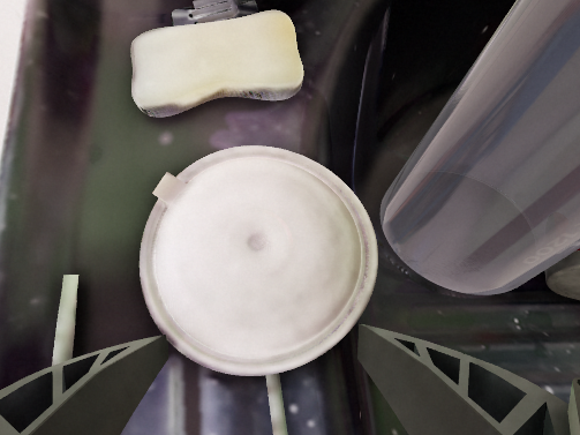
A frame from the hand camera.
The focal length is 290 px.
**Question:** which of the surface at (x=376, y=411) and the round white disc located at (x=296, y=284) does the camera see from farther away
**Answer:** The surface at (x=376, y=411).

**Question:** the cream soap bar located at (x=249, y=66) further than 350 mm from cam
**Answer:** No.

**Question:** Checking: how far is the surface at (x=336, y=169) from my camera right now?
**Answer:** 192 mm.

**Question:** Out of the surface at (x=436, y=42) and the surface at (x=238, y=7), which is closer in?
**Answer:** The surface at (x=238, y=7).

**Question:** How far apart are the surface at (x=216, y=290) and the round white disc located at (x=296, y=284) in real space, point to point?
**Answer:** 32 mm.

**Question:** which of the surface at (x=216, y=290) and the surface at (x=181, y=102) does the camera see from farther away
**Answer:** The surface at (x=181, y=102).

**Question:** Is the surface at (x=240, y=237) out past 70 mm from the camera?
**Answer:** Yes.

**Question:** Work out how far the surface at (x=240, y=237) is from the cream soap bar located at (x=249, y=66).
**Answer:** 89 mm.

